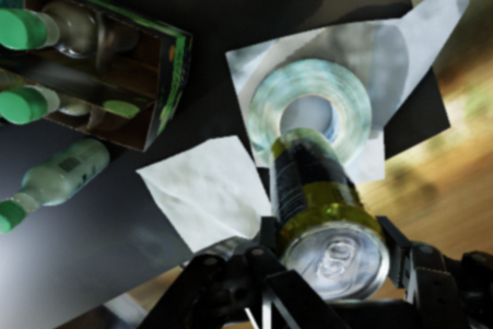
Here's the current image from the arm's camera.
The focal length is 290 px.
1. I'd like the distance from the camera to the cardboard bottle box at (144, 75). Measure in m.
0.320 m
2. would the white paper napkin at (218, 171) be more than 0.071 m across
yes
